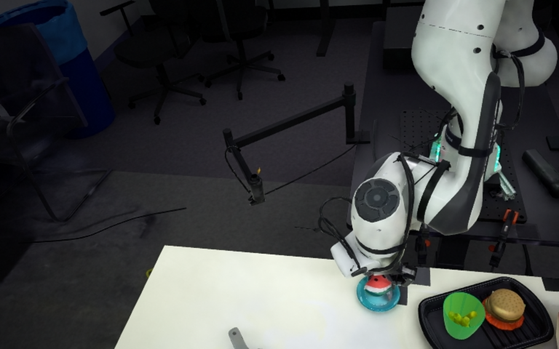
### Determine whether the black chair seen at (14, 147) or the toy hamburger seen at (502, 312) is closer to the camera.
The toy hamburger

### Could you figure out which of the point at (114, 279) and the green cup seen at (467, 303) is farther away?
The point at (114, 279)

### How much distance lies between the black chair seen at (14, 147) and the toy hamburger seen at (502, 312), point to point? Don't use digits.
Seven feet

